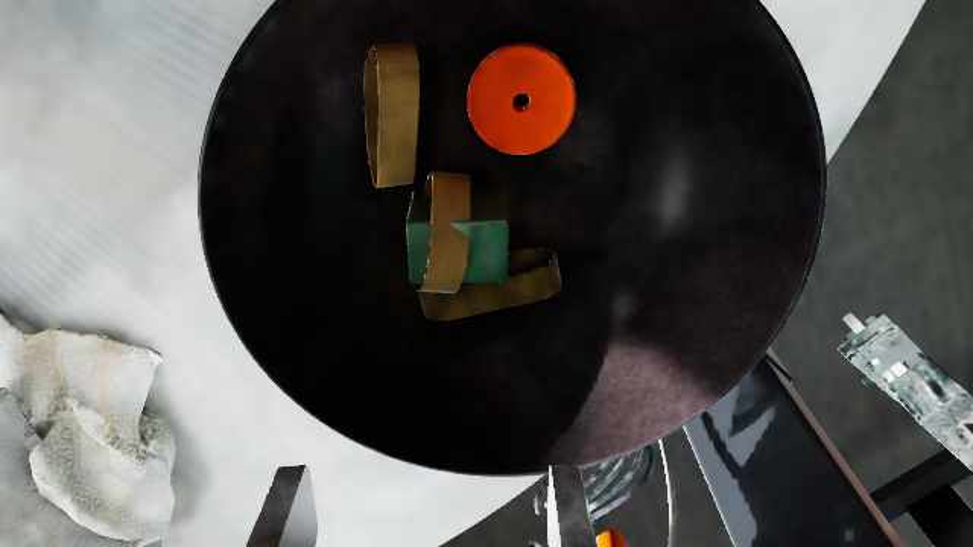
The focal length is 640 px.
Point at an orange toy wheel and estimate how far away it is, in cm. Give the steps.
Position in the image: (534, 134)
Endpoints: (521, 42), (521, 154)
Size in the image = 154 - 42 = 112 px
Real size ≈ 3.7 cm
Depth = focal length * real size / size in the image = 640 * 3.7 / 112 = 21.1 cm
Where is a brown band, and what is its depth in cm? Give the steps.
Position in the image: (438, 275)
Endpoints: (439, 291), (447, 173)
Size in the image = sqrt((447 - 439)^2 + (291 - 173)^2) = 118 px
Real size ≈ 4.0 cm
Depth = focal length * real size / size in the image = 640 * 4.0 / 118 = 21.7 cm
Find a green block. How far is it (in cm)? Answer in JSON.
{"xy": [485, 219], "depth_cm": 21.1}
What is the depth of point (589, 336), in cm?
24.8
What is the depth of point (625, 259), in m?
0.245
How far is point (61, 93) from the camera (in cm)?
22.1
